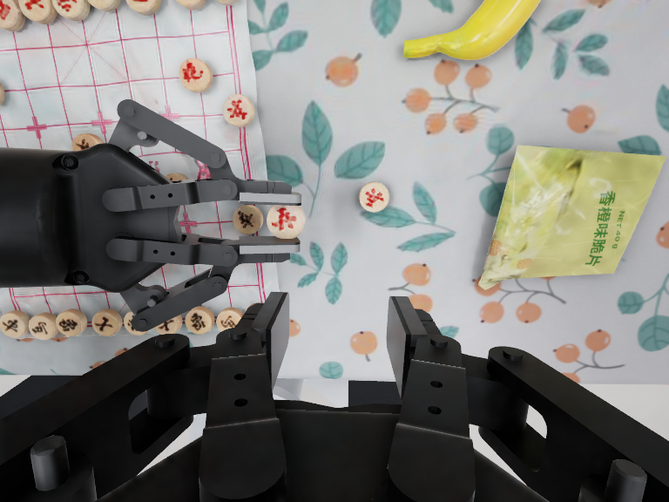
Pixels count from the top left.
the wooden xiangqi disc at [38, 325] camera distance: 0.364m.
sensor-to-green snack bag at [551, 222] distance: 0.312m.
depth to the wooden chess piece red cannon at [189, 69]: 0.306m.
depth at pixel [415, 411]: 0.072m.
